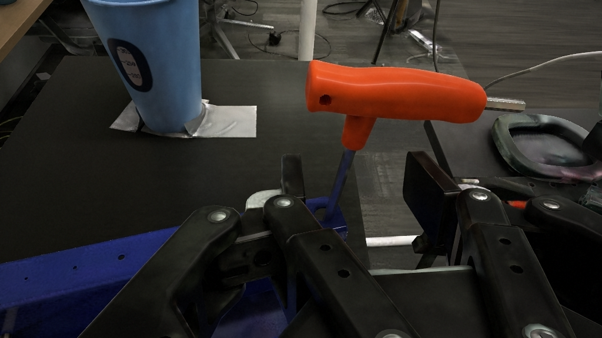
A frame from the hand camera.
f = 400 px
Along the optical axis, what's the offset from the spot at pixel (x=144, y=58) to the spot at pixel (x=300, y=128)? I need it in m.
0.090

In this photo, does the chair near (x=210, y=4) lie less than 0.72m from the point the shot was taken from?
No.

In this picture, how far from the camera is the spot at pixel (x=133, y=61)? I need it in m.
0.304

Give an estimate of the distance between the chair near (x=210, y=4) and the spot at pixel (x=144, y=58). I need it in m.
1.627

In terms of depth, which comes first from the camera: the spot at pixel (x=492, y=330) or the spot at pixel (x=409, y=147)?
spot at pixel (x=492, y=330)

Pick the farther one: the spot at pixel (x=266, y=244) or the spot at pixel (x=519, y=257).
spot at pixel (x=266, y=244)

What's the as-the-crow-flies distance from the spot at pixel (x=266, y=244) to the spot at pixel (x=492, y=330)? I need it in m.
0.059

